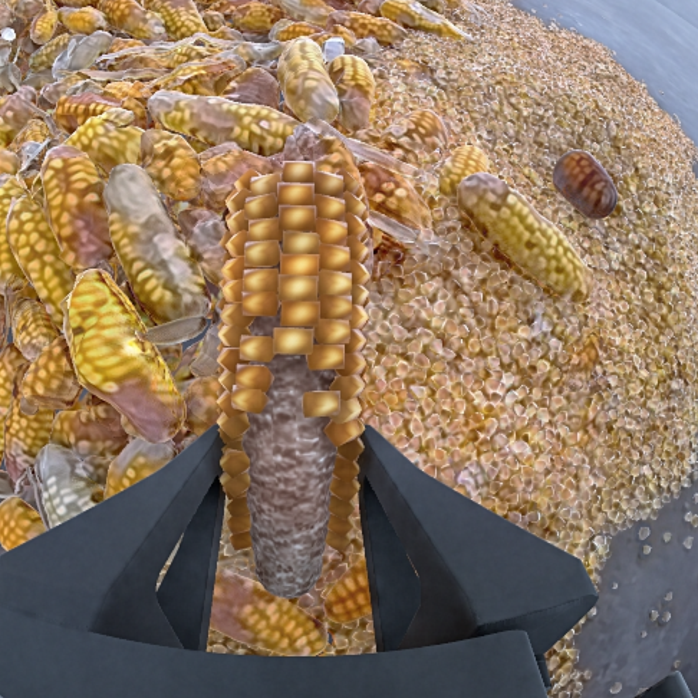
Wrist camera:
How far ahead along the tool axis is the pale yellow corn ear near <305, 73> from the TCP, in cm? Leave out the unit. 17.2
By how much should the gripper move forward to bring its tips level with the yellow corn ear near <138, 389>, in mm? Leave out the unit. 42
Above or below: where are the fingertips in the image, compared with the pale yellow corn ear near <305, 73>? Below.
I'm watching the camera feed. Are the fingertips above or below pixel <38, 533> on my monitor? Above.
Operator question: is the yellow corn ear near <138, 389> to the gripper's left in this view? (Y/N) Y.
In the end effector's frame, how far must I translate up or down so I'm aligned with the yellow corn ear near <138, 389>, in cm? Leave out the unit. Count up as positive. -1.3
